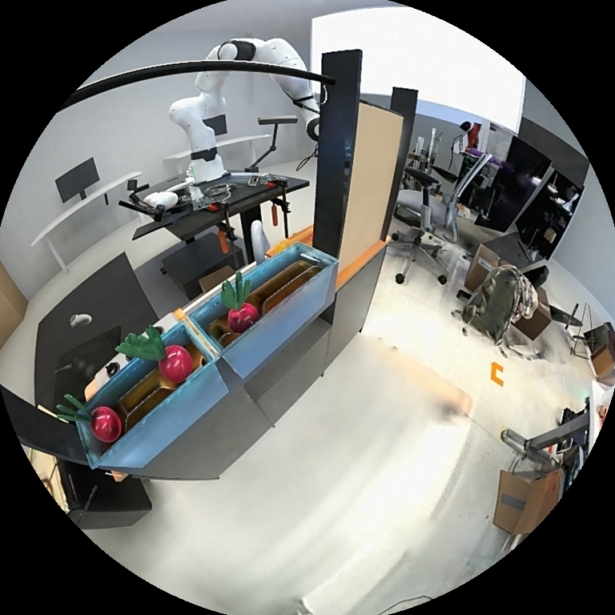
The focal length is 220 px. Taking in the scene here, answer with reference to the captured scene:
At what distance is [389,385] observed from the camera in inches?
38.07

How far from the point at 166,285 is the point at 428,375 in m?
1.827

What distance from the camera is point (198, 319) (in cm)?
31.5

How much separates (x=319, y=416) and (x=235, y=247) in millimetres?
1226

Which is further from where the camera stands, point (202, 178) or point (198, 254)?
point (198, 254)

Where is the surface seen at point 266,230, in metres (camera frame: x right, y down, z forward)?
(-0.384, -0.720, 1.931)

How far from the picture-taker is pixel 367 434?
32.01 inches

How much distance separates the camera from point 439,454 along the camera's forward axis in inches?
28.04

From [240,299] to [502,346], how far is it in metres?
1.678

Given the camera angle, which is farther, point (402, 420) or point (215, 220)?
point (402, 420)

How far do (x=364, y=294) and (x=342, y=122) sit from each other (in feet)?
2.095

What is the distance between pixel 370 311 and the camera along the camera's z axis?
128.5cm

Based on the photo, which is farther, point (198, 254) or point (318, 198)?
point (198, 254)

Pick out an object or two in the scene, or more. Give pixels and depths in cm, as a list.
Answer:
- red radish [104, 420]: 18.0 cm
- blue planter [282, 276]: 40.1 cm
- grey faucet [261, 239]: 38.5 cm

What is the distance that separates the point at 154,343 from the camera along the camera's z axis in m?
0.234

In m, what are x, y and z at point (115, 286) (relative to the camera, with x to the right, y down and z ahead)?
(-1.719, -0.190, 1.427)

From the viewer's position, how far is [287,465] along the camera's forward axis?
72.4 cm

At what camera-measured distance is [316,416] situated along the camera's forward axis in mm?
875
